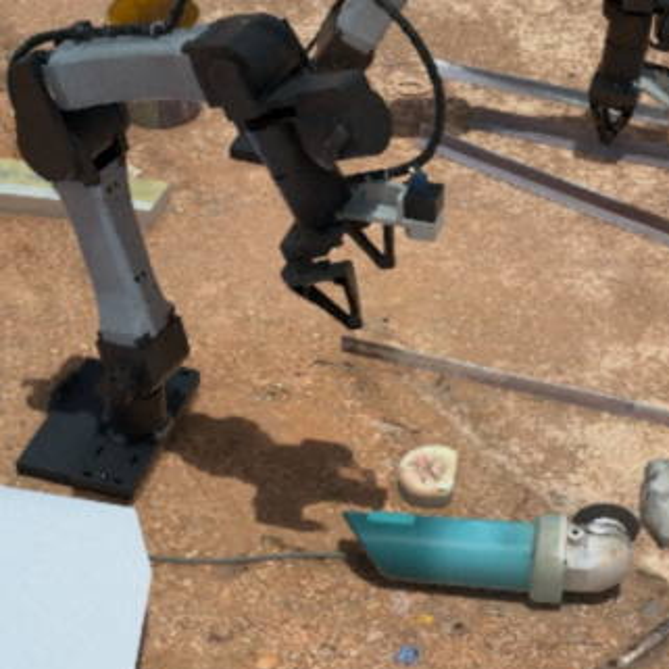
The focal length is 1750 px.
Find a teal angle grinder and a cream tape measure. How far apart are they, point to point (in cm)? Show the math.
Teal angle grinder: at (576, 565), depth ≈ 174.9 cm
Cream tape measure: at (415, 486), depth ≈ 185.7 cm
Offset in the image plane ≈ 18.3 cm
Depth offset = 185.7 - 174.9 = 10.8 cm
Distance = √(offset in the image plane² + depth offset²) = √(18.3² + 10.8²) = 21.2 cm
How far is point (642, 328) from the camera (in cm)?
212.4
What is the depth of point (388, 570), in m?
1.76
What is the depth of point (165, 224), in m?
2.20
